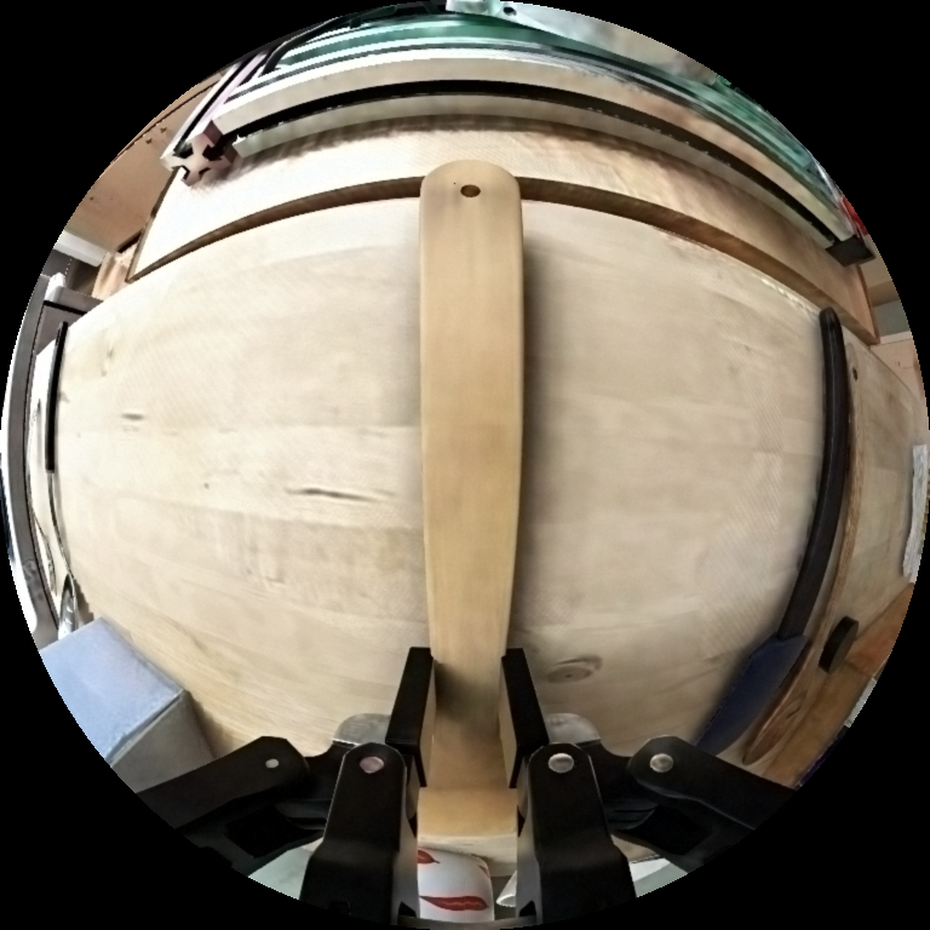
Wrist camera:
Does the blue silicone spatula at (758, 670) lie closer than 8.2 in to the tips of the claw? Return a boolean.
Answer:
true
